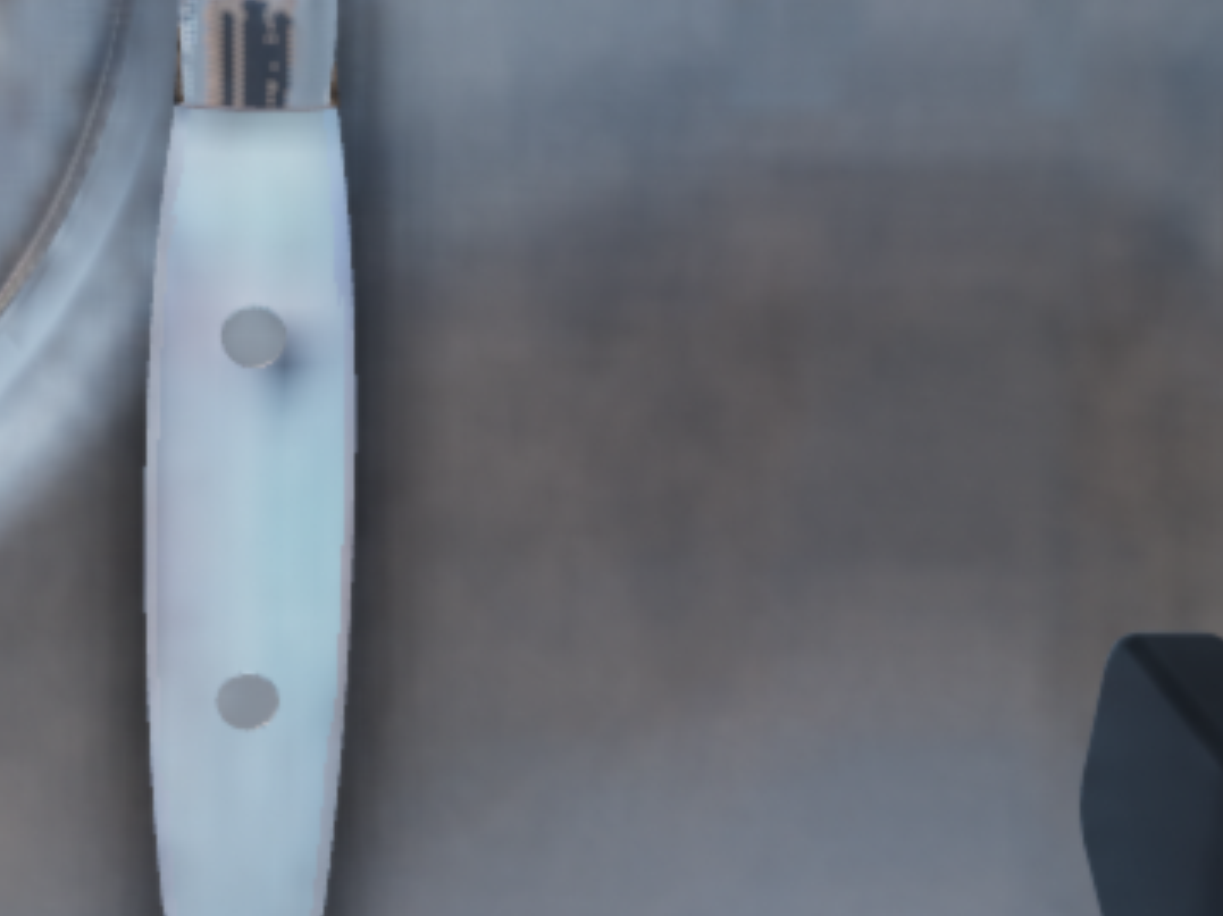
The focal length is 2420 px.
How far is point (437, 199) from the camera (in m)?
0.199
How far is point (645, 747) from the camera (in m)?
0.210
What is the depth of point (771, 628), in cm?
20.6
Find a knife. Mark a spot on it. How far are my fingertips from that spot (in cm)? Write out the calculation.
Where the fingertips would meet: at (273, 734), depth ~ 10.7 cm
Knife: at (226, 505), depth ~ 19.5 cm
Forward = object depth - fingertip depth = 19.5 - 10.7 = 8.8 cm
Right of the fingertips ~ -0.4 cm
Down from the fingertips ~ -0.8 cm
Straight-line distance = sqrt(forward**2 + right**2 + down**2) = sqrt(8.8**2 + (-0.4)**2 + (-0.8)**2) = 8.8 cm
